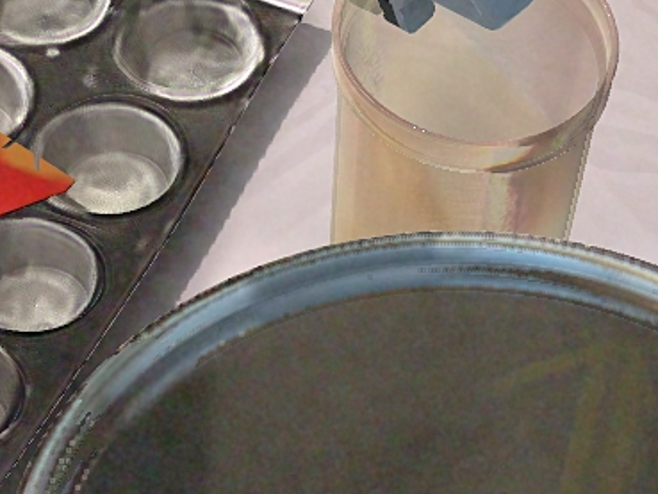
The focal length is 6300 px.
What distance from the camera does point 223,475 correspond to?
2.571 meters

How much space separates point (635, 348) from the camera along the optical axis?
2537mm

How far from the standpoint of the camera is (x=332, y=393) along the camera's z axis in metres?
2.571

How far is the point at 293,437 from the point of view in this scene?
2.581 metres

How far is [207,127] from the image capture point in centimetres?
296.5

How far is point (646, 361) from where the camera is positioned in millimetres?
2539

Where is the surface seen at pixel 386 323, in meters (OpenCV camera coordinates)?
(0.023, 0.031, 2.550)

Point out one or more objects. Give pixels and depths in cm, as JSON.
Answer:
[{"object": "dark muffin tray", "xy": [136, 50], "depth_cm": 301.8}]

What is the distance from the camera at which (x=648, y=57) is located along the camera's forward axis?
9.914 feet

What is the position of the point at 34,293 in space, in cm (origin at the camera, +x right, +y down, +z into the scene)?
(-13.6, 2.1, 292.1)

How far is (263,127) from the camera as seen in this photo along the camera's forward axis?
2.993m
